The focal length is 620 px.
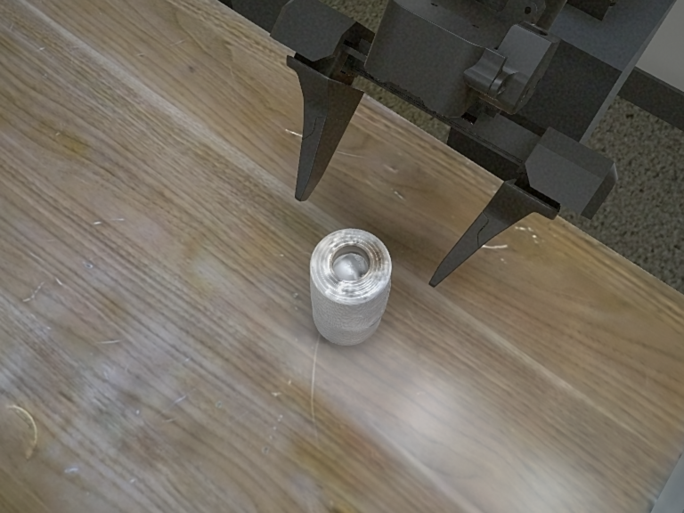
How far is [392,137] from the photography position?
511 mm

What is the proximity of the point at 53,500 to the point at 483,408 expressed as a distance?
0.295 metres

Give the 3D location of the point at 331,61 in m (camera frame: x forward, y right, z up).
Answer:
(0.322, -0.005, 0.101)

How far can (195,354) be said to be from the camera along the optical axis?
17.62 inches

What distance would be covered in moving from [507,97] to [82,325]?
0.351 m

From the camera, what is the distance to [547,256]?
470 millimetres

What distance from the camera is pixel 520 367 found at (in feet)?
1.442

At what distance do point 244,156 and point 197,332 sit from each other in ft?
0.491

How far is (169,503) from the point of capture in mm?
411

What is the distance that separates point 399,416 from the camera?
429 mm

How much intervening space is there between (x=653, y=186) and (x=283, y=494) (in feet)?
4.388

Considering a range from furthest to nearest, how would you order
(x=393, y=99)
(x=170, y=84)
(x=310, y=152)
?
(x=393, y=99) > (x=170, y=84) > (x=310, y=152)

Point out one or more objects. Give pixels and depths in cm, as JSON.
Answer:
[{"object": "white string spool", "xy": [357, 280], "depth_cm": 35.8}]

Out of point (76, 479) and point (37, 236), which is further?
point (37, 236)

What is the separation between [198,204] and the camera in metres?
0.492

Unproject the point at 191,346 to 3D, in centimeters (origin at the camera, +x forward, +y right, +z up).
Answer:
(45.0, -10.8, -6.5)

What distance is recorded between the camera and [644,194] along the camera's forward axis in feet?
4.762

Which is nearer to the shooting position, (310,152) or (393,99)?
(310,152)
